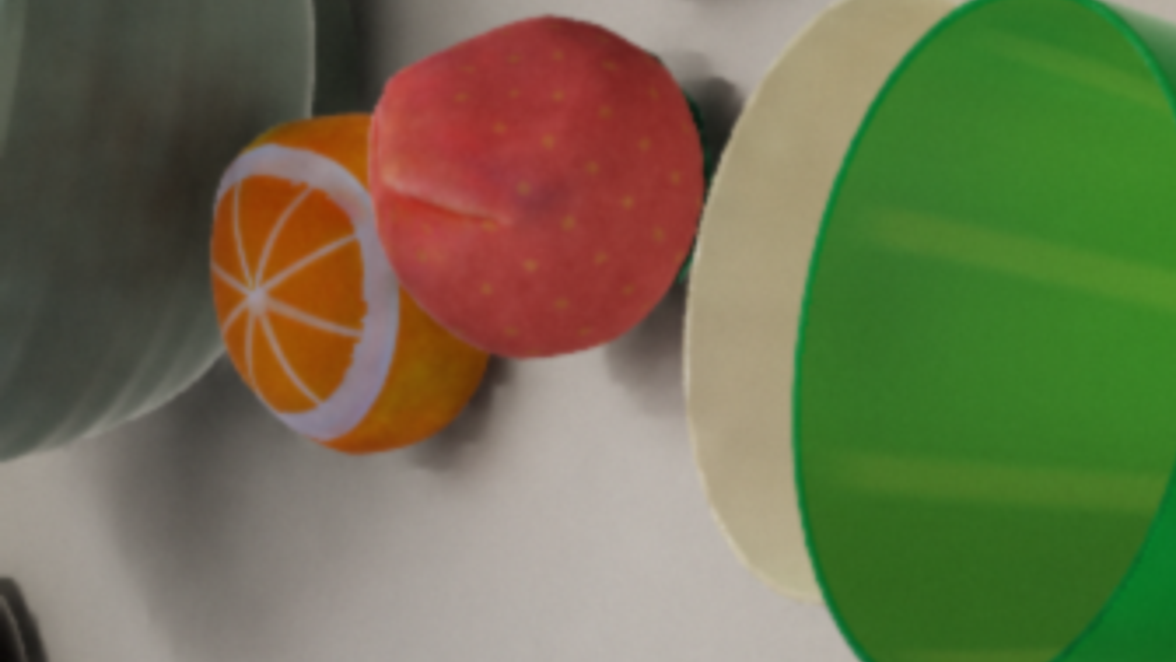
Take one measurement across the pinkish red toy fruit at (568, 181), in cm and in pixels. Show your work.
Real size ≈ 5.3 cm
Opposite edges: (374, 221), (710, 153)
Size in the image = √((710 - 374)² + (221 - 153)²) = 343 px
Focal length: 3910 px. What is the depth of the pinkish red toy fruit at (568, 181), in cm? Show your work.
Distance = focal length × real size / size in the image = 3910 × 5.3 / 343 = 60.4 cm
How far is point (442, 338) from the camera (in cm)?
66.3
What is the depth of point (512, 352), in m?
0.612
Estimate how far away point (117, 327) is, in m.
0.699
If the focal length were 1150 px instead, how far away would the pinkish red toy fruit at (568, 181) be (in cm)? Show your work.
Distance = focal length × real size / size in the image = 1150 × 5.3 / 343 = 17.8 cm
